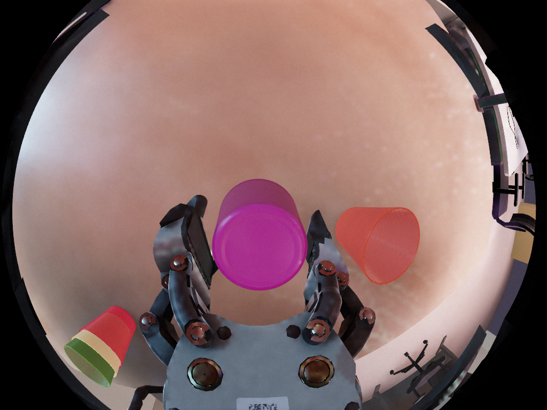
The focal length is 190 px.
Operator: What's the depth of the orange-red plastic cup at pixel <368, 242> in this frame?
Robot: ~22.4 centimetres.
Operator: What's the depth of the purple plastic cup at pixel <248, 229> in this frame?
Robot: ~10.1 centimetres.
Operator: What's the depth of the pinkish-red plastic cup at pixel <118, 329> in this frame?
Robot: ~16.0 centimetres.
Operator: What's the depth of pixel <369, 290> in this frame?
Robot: ~25.1 centimetres.
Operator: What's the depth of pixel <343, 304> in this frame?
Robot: ~8.3 centimetres.
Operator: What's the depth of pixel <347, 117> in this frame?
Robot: ~21.1 centimetres.
